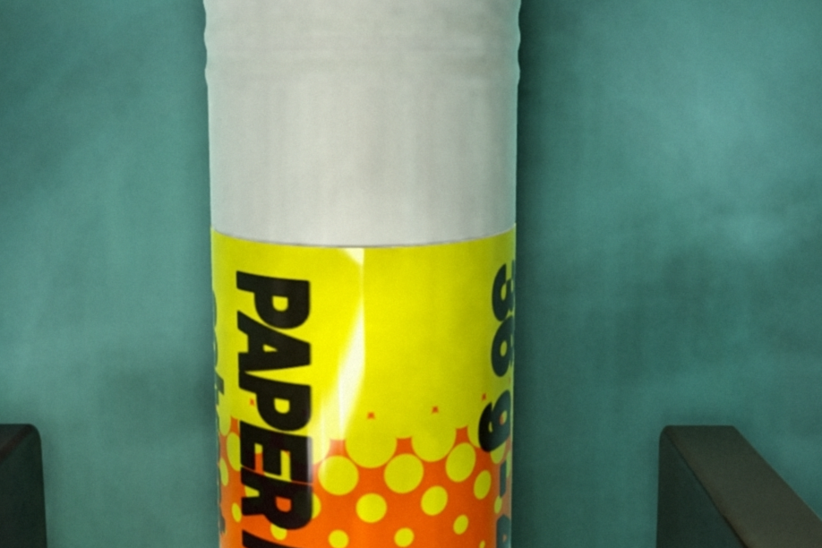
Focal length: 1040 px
Q: lateral/vertical alignment correction for the spot at 813,86
(A) right 5 centimetres, then up 4 centimetres
(B) left 5 centimetres, then down 4 centimetres
(C) left 5 centimetres, then up 4 centimetres
(D) right 5 centimetres, then down 4 centimetres
A: A
Q: Quick one: depth of the spot at 813,86?
(A) 11 centimetres
(B) 8 centimetres
(C) 5 centimetres
A: A
